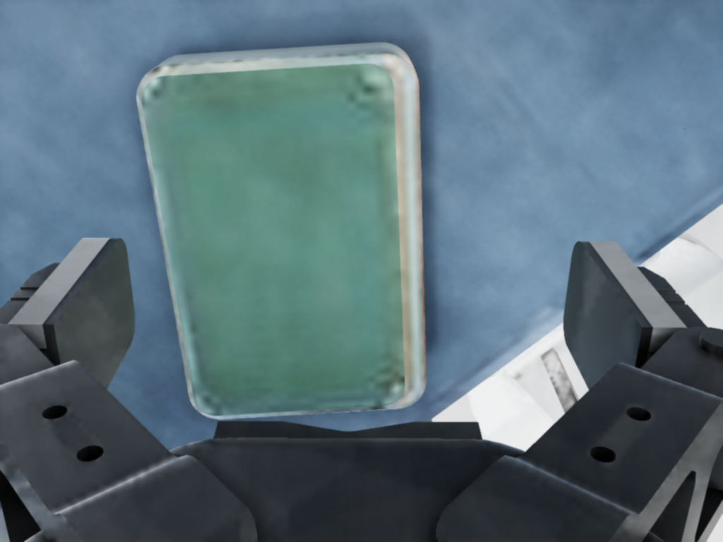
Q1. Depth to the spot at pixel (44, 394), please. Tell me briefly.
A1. I'd say 83 millimeters.

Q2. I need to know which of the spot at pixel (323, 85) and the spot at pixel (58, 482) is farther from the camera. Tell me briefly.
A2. The spot at pixel (323, 85) sits farther back.

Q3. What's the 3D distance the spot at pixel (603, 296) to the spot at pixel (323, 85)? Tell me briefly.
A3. Roughly 100 millimeters in a straight line.

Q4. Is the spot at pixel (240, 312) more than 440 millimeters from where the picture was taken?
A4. nope

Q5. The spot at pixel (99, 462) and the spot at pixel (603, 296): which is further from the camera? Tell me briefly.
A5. The spot at pixel (603, 296) is deeper.

